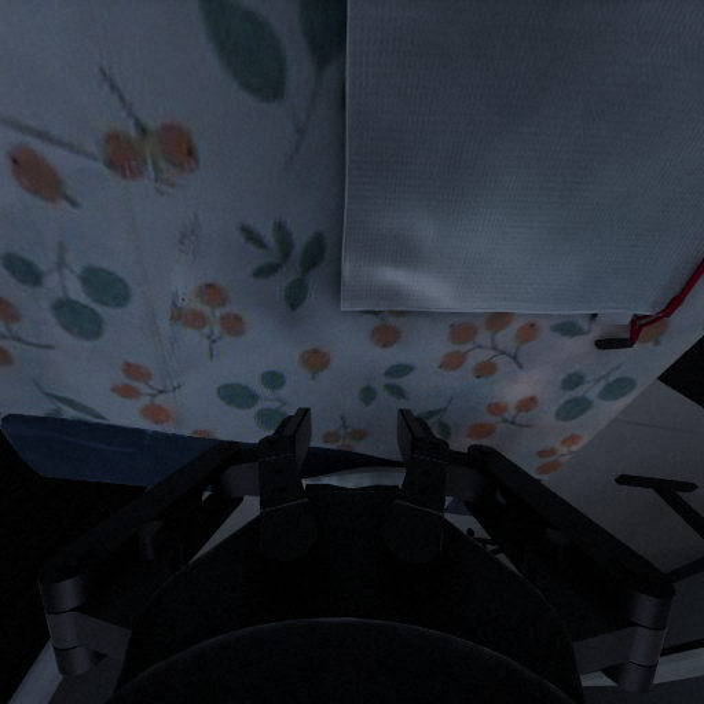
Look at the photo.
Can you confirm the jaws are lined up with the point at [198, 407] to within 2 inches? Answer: no
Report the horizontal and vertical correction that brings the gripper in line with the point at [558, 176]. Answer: 4.6 inches right / 5.6 inches up
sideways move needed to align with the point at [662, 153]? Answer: 6.6 inches right
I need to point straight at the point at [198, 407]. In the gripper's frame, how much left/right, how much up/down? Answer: 5.7 inches left / 0.9 inches down
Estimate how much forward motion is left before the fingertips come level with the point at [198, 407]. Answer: 3.2 inches
